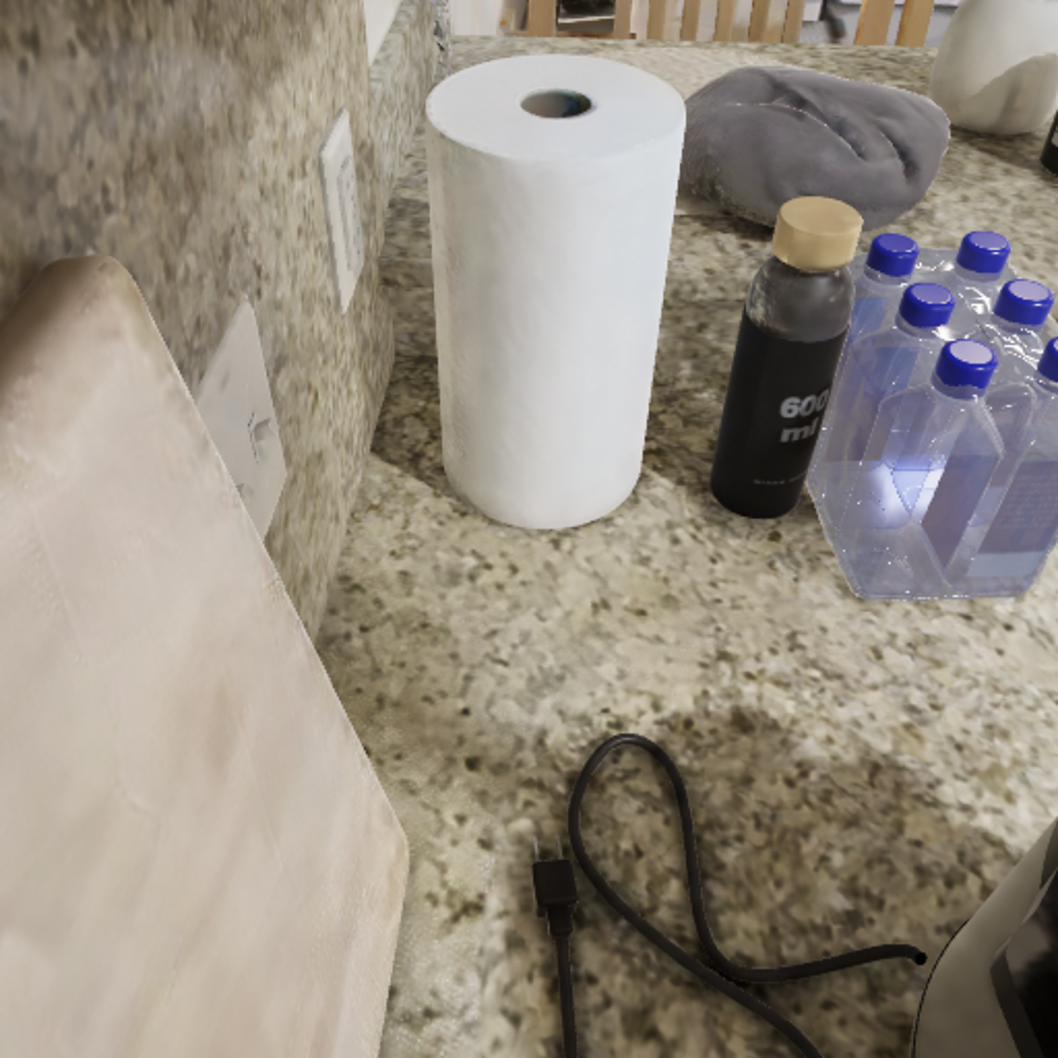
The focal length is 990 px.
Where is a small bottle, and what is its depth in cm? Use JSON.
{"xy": [806, 277], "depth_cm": 60.2}
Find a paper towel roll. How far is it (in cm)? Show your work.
Location: (579, 333)
Edge pixels: (554, 53), (554, 528)
Size in the image = 528 - 53 = 475 px
Physical size ≈ 31.5 cm
Distance from the camera = focal length · physical size / size in the image = 990 · 31.5 / 475 = 65.7 cm
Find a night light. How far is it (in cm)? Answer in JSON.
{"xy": [1025, 25], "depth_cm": 86.5}
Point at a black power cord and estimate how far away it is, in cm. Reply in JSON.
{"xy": [773, 1017], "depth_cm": 47.1}
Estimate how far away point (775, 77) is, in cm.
86.8
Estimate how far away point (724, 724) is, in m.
0.60
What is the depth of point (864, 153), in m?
0.78
